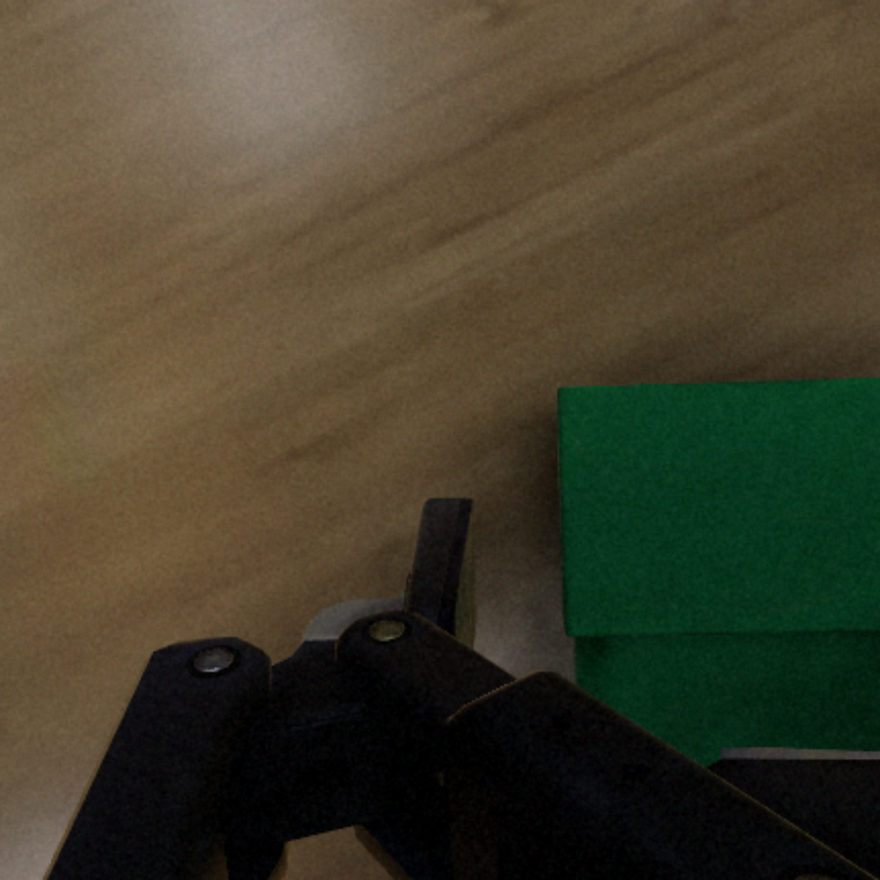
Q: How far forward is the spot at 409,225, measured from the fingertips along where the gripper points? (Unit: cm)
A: 3.5
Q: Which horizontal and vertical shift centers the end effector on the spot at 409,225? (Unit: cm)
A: 5.9 to the left / 4.4 up
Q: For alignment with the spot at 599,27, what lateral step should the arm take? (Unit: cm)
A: 2.3 to the left
